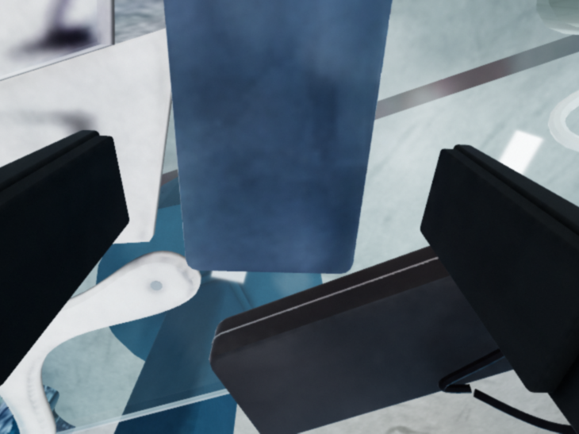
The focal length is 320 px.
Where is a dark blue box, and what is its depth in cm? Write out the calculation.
Location: (262, 134)
Edge pixels: (172, 99), (377, 99)
Size in the image = 377 − 172 = 205 px
Real size ≈ 6.3 cm
Depth = focal length × real size / size in the image = 320 × 6.3 / 205 = 9.8 cm
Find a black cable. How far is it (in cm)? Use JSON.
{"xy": [459, 374], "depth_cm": 12.7}
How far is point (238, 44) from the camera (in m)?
0.09
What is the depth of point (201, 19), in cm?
8.9
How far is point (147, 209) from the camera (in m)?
0.12
